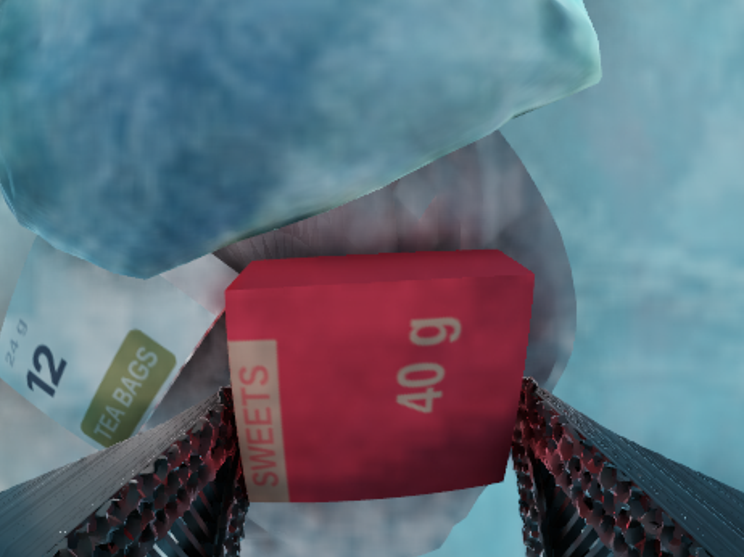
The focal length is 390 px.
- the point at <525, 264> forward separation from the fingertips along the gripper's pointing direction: 1.8 centimetres
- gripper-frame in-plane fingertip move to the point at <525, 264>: right 3.8 centimetres, up 3.1 centimetres
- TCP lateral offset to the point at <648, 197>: right 7.2 centimetres
